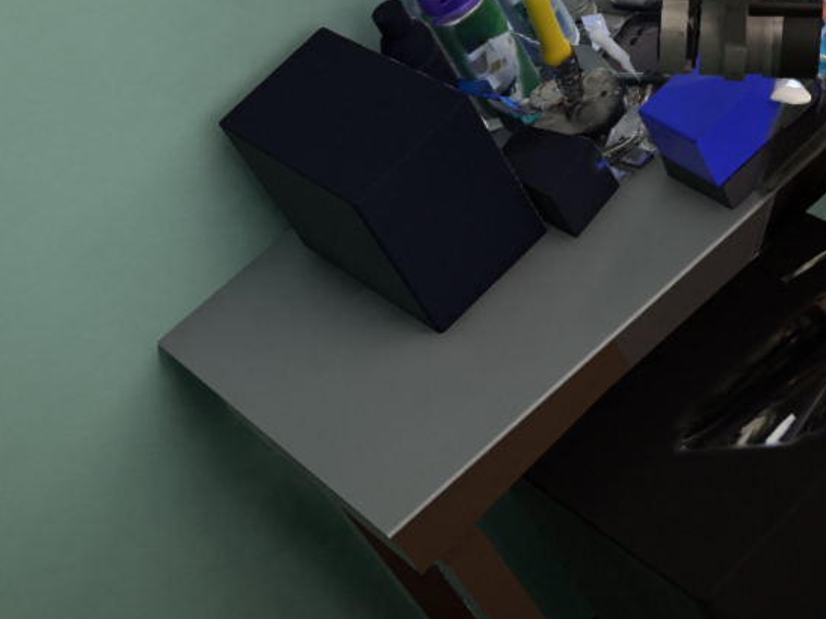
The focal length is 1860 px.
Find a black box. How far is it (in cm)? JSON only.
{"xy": [440, 201], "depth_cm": 161.0}
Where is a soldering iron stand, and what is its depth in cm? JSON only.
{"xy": [588, 110], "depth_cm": 171.3}
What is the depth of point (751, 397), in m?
1.66
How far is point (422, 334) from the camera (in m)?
1.68
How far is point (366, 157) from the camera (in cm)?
160.0
